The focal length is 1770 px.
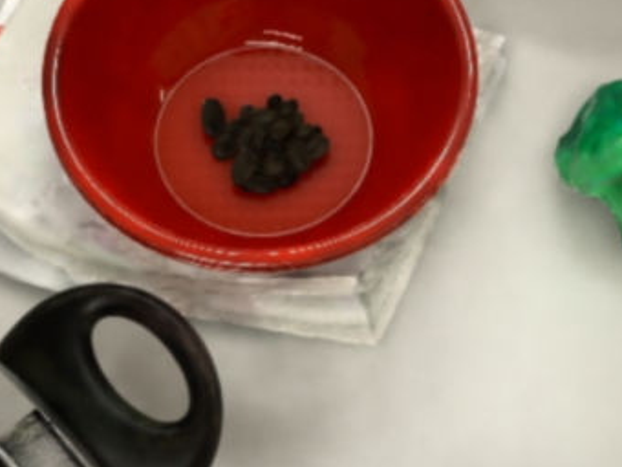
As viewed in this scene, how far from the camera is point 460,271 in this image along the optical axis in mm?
690

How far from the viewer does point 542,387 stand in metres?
0.669

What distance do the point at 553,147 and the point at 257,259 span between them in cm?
15.6

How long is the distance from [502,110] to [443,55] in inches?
2.33

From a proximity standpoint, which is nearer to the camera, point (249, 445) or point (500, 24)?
point (249, 445)

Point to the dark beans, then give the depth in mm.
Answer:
(282,151), 696 mm

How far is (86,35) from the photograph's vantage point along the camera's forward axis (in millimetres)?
677

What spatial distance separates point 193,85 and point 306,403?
0.461 ft

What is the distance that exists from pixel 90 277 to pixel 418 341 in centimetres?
12.8

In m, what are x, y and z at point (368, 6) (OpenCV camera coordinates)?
(0.023, -0.090, 0.704)

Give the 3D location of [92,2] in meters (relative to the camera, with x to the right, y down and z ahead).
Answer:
(-0.084, -0.088, 0.676)

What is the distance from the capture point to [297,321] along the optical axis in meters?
0.676

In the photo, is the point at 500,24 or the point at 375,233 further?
the point at 500,24

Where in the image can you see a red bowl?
(180, 37)

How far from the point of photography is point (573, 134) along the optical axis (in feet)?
2.249

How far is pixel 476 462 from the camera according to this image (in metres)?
0.656

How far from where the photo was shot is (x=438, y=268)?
2.267 feet

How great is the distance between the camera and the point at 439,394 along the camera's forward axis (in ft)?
2.191
